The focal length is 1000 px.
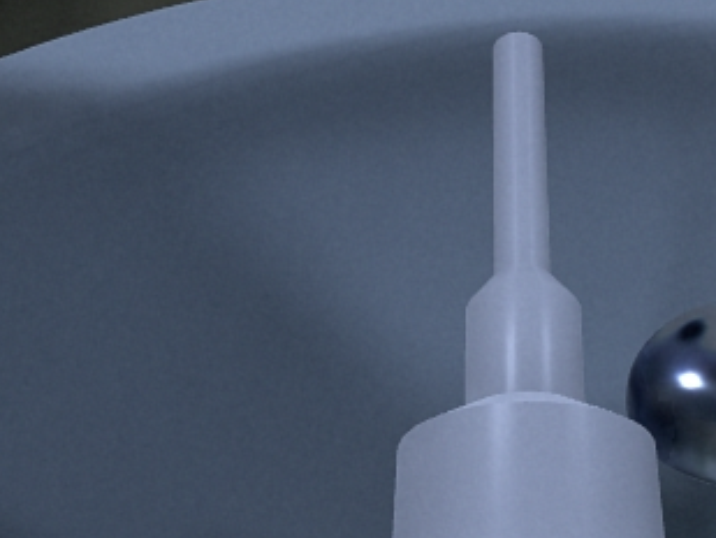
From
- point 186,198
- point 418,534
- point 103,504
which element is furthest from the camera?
point 186,198

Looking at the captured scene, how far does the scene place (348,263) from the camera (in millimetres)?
378

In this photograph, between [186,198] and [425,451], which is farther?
[186,198]

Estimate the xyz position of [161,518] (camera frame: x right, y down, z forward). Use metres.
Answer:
(-0.065, 0.083, 0.333)

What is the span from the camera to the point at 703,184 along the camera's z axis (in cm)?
36.2

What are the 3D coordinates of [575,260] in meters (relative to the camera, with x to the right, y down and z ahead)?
(0.083, -0.003, 0.376)

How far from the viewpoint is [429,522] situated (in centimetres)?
8.3

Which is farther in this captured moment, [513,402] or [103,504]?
[103,504]

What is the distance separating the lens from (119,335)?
0.35 metres

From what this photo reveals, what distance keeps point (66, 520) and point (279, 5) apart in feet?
0.66

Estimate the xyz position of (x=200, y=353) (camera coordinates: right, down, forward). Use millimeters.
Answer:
(-55, 30, 358)

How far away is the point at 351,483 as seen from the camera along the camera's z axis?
1.182 feet

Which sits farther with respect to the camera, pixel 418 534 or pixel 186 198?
pixel 186 198

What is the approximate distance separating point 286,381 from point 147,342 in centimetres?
5.1

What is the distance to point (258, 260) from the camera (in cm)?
37.0

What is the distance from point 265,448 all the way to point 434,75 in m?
0.15

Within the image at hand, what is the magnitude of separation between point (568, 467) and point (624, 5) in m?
0.32

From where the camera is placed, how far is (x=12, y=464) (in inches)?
12.27

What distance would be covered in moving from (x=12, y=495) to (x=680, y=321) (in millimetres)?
234

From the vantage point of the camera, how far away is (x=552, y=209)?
0.38m

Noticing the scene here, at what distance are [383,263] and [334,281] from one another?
20 mm

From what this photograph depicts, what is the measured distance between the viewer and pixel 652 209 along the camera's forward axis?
0.37 metres

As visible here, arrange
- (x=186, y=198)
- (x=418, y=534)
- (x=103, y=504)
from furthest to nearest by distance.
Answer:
(x=186, y=198)
(x=103, y=504)
(x=418, y=534)
